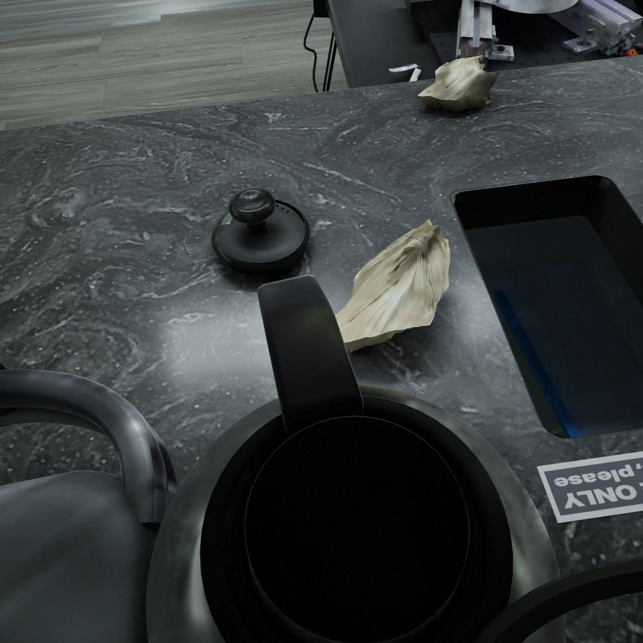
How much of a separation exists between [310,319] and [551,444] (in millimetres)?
219

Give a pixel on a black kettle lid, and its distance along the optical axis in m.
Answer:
(270,241), 0.398 m

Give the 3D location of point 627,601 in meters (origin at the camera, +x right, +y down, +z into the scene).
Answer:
(0.160, 0.146, 0.267)

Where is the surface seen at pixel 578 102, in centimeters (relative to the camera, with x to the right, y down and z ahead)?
(26.0, -22.3, 51.9)

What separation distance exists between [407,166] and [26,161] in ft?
1.227

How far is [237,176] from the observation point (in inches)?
18.80

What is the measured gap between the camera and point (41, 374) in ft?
0.866

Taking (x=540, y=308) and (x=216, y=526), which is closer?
(x=216, y=526)

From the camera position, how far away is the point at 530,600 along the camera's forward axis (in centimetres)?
11.6

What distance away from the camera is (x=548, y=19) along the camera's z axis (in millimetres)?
841

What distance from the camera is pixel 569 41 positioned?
787 millimetres

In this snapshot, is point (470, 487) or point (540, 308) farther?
point (540, 308)

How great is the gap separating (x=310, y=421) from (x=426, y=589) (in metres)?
0.055

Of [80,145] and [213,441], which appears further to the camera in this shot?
[80,145]

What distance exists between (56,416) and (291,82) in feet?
6.983

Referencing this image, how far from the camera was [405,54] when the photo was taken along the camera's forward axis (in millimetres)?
822

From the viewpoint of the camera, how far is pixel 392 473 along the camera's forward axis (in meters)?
0.134

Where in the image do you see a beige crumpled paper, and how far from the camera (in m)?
(403, 293), 0.336 m

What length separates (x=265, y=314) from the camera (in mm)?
179
